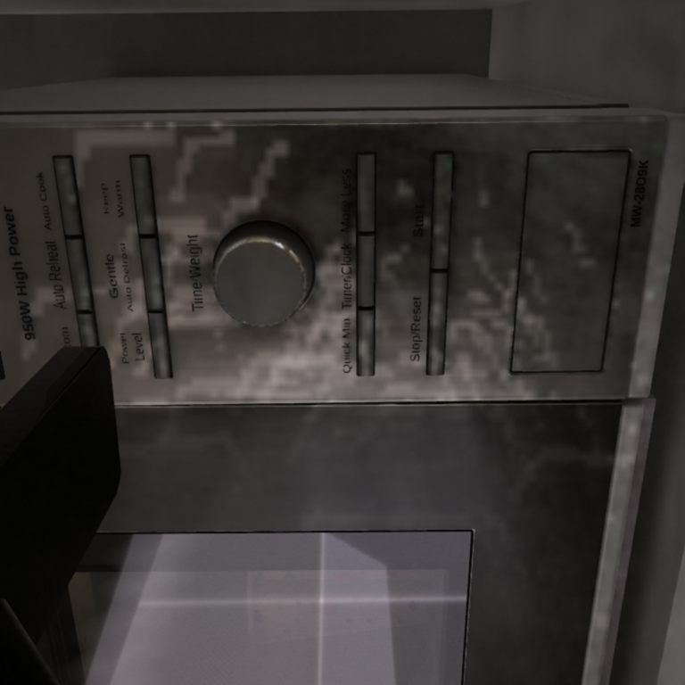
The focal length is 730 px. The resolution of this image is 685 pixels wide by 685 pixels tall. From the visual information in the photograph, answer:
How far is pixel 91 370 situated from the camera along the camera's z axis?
9.1cm

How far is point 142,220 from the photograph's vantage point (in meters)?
0.208

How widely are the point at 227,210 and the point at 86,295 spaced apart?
0.163 feet

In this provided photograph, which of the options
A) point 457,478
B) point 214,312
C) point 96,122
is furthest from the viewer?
point 457,478

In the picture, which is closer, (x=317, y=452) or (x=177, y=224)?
(x=177, y=224)

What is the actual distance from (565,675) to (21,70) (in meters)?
0.518

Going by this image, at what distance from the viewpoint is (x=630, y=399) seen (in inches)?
9.29

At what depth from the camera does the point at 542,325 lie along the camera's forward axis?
0.731 ft

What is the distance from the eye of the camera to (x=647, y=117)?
7.90 inches

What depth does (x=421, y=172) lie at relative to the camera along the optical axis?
206mm

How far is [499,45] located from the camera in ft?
1.631

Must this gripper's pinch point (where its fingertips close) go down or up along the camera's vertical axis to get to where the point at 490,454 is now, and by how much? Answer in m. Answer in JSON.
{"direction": "down", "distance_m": 0.031}

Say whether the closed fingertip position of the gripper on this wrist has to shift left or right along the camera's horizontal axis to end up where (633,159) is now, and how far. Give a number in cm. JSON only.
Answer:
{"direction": "right", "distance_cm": 7.0}

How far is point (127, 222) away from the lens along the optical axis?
0.689 ft

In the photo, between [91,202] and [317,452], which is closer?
[91,202]

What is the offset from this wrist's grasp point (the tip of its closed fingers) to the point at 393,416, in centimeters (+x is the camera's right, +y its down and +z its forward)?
(0.5, 1.8, 12.2)

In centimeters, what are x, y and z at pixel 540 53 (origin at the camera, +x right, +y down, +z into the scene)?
(10.7, -15.6, 39.6)

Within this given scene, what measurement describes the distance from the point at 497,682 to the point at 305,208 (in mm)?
193

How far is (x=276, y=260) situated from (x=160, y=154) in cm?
4.4

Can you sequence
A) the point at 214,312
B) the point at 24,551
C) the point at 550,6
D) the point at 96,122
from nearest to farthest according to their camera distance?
the point at 24,551 < the point at 96,122 < the point at 214,312 < the point at 550,6

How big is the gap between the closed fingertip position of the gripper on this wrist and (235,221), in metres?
0.113

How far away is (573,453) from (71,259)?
16.8 centimetres

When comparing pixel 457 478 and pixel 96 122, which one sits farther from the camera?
pixel 457 478

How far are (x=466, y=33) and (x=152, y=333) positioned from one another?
40.0cm

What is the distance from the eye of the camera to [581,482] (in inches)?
9.64

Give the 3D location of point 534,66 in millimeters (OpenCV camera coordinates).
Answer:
(107, -154, 408)

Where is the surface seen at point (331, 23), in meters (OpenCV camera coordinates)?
(-0.008, -0.226, 0.520)
